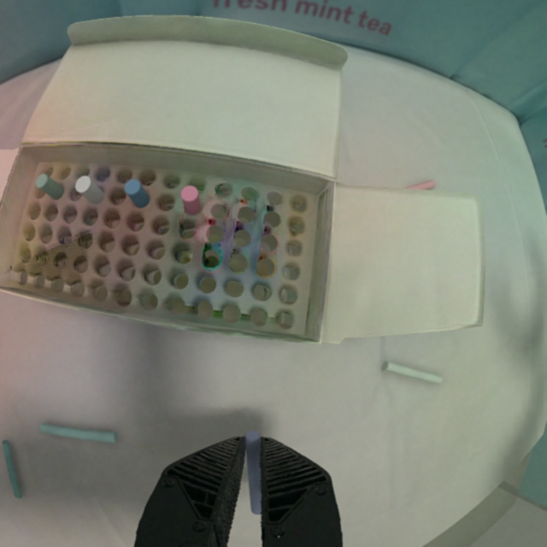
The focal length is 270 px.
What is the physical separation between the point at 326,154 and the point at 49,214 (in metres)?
0.154

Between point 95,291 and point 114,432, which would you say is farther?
point 114,432

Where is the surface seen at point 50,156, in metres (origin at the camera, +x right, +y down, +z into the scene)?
(-0.125, -0.065, 0.108)

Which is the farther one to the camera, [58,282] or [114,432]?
[114,432]

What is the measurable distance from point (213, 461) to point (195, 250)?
0.097 meters

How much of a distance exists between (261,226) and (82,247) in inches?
3.81

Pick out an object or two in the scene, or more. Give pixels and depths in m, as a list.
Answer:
- teal chalk stick (53, 428): 0.139 m
- green chalk stick (55, 188): 0.107 m
- white chalk stick (391, 366): 0.197 m
- blue chalk stick (140, 201): 0.117 m
- pink chalk stick (189, 200): 0.112 m

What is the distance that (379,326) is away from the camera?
110 millimetres

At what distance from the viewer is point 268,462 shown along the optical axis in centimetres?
9.6

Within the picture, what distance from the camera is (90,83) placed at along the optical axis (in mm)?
98

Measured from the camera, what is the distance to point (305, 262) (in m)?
0.140

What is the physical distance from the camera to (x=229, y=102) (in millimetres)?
114

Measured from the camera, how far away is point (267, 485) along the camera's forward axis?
8.0 centimetres

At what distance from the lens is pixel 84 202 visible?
118 millimetres

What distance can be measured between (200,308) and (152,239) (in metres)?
0.067

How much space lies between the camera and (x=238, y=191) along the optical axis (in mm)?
135

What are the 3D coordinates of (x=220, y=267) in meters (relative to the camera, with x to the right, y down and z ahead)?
(-0.026, -0.003, 0.130)

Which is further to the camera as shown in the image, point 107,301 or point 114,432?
point 114,432
